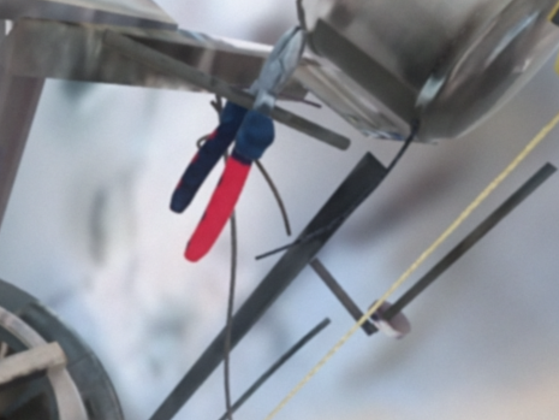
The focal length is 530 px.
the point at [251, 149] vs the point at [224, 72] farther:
The point at [224, 72].
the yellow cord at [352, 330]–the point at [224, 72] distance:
220 mm.
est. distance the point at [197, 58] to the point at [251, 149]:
84 mm.
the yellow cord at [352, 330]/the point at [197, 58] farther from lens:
The point at [197, 58].
